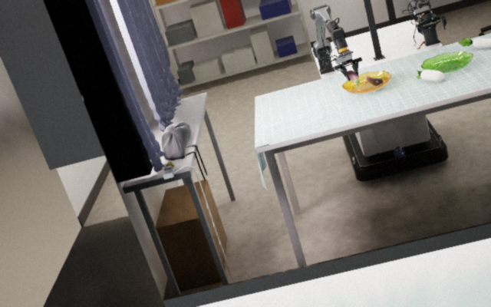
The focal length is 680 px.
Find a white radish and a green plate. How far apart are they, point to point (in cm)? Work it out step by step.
White radish: at (428, 74), depth ≈ 323.4 cm
Green plate: at (452, 62), depth ≈ 339.7 cm
Difference across the image ≈ 18.2 cm
Depth difference = 339.7 - 323.4 = 16.3 cm
Straight-line distance = √(difference across the image² + depth difference²) = √(18.2² + 16.3²) = 24.4 cm
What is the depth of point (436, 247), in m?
3.285
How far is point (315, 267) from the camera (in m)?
3.338
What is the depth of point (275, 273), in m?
3.361
